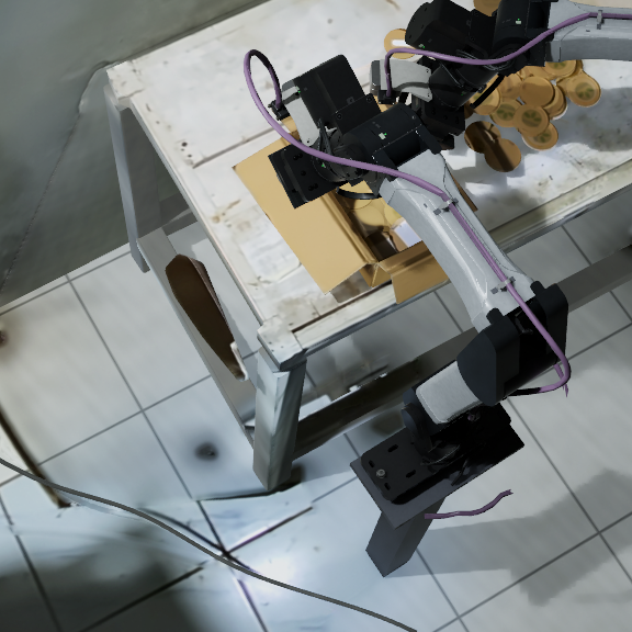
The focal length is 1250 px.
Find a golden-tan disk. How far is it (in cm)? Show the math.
Position in the image: (529, 90)
Edge pixels: (518, 92), (555, 92)
Apparent size = 555 - 518 = 37 px
True size ≈ 5.4 cm
Depth = focal length * true size / apparent size = 1250 * 5.4 / 37 = 182.4 cm
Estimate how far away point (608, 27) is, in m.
1.458
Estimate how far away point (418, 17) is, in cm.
153.8
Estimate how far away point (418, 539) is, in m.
2.013
